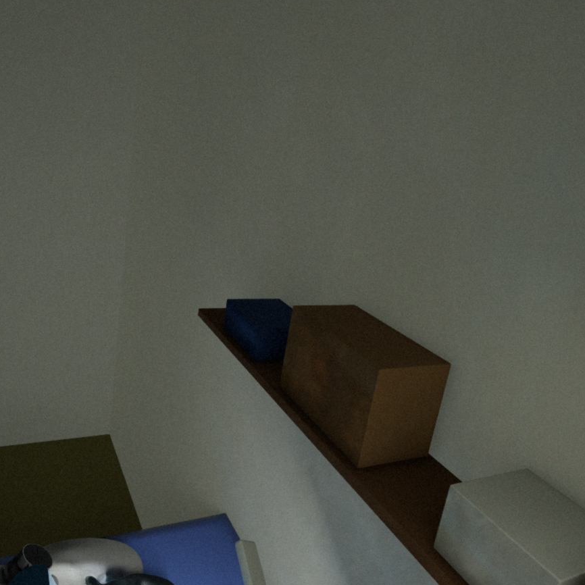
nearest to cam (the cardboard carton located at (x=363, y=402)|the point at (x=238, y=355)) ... the cardboard carton located at (x=363, y=402)
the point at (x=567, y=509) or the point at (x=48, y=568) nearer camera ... the point at (x=567, y=509)
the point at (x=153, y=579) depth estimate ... 1254 millimetres
